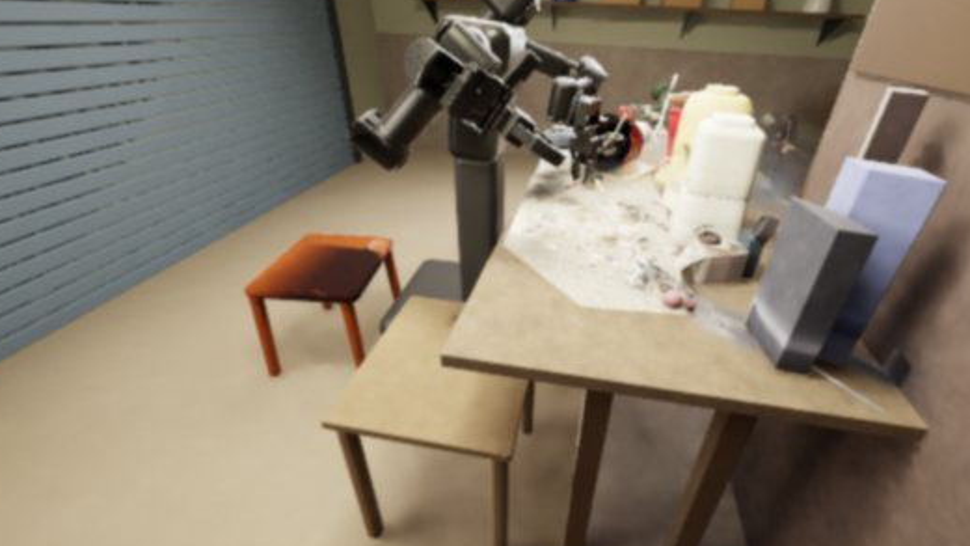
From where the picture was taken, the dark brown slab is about 60.7 cm away.
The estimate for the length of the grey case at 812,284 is 26.2 cm.
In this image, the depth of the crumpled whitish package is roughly 84.3 cm.
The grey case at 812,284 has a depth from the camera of 58.3 cm.
